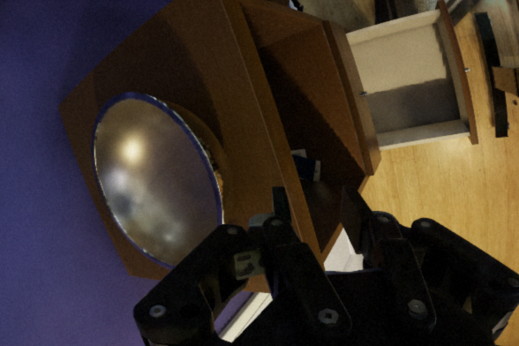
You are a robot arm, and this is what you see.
<question>what sideways move puts the gripper in line with pixel column 257, row 23? A rough figure will do. Use a full sentence.</question>
<answer>I need to move sideways to line up with pixel column 257, row 23, and the move is 0.04 m to the left.</answer>
<question>Compute the displacement from the fingertips to pixel column 251, row 30 in the end-effector frame. A rough figure will do. Use a full sentence.</question>
<answer>In gripper coordinates, the offset from the fingertips to pixel column 251, row 30 is 0.04 m to the left, 0.13 m up and 0.38 m forward.</answer>
<question>How far is the metal bowl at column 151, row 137 displaced sideways from the gripper fingers? A rough figure will do. Use a full sentence.</question>
<answer>Measured left/right from the fingertips, the metal bowl sits 0.16 m to the left.</answer>
<question>Looking down the gripper's axis, how far ahead of the tips is pixel column 258, row 189? A rough figure will do. Use a full sentence.</question>
<answer>The forward offset of pixel column 258, row 189 from the gripper's fingertips along the tool axis is 0.14 m.</answer>
<question>What's the sideways correction so the jaws line up with pixel column 258, row 189? A rough figure will do. Use a full sentence.</question>
<answer>Measured sideways from the fingers, the position of pixel column 258, row 189 is 0.03 m to the left.</answer>
<question>How far past the fingertips, in the pointing direction, is the metal bowl? A rough figure will do. Use a full sentence.</question>
<answer>For the fingertips to be even with the metal bowl, the arm must advance 0.19 m.</answer>
